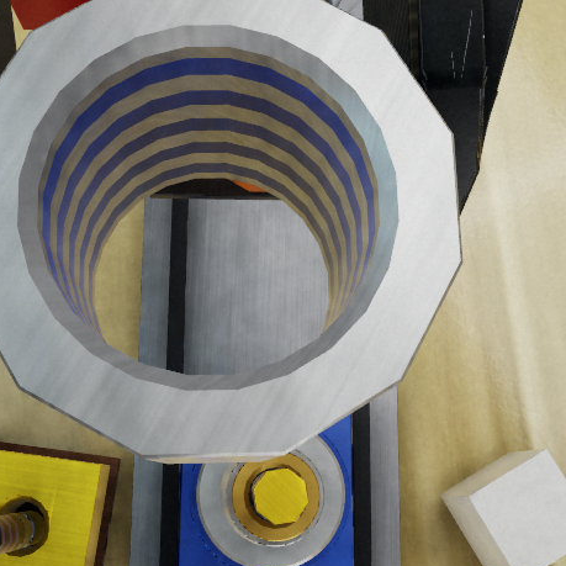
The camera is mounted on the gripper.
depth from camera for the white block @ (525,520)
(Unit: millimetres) The distance from the camera to the white block @ (525,520) is 306 millimetres.
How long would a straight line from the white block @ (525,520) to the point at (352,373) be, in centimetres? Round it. The white block @ (525,520) and the point at (352,373) are 24 centimetres apart.
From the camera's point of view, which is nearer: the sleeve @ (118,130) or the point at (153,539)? Looking at the sleeve @ (118,130) and the point at (153,539), the camera sits closer to the sleeve @ (118,130).
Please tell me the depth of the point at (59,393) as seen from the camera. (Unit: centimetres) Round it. The point at (59,393) sits 8 centimetres from the camera.
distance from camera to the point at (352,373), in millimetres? Looking through the camera, the point at (352,373) is about 83 millimetres away.
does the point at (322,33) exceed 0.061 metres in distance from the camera Yes.
